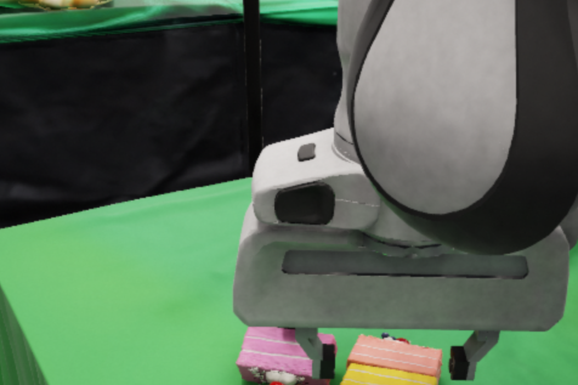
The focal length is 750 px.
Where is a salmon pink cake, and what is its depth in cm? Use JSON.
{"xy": [377, 349], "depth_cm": 54.4}
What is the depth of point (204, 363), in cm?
56.4
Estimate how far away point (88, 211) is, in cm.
77.0
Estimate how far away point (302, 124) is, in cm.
129.6
